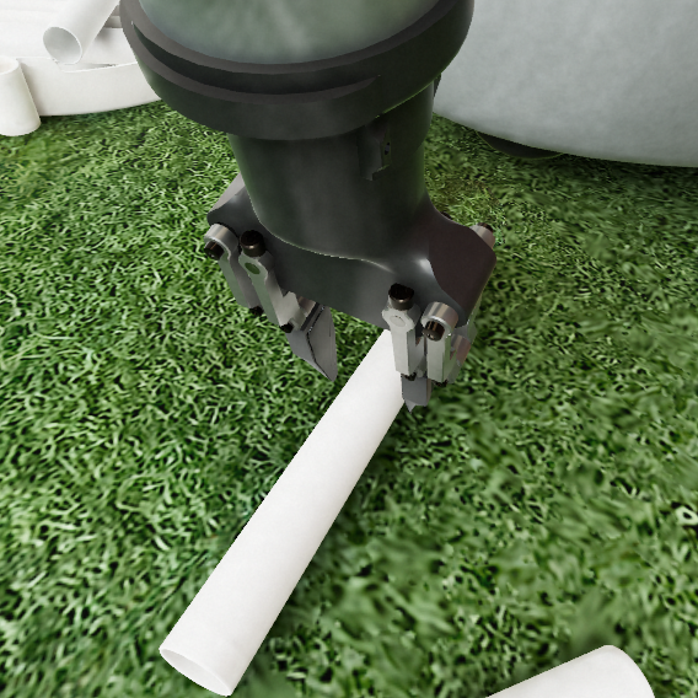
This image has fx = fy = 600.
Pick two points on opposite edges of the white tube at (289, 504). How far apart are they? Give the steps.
Physical size ≈ 2.9 cm
Edges: (269, 491), (328, 530)
Apparent size = √((328 - 269)² + (530 - 491)²) = 71 px
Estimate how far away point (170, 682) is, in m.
0.217
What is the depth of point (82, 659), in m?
0.221
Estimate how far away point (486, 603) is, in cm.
24.6
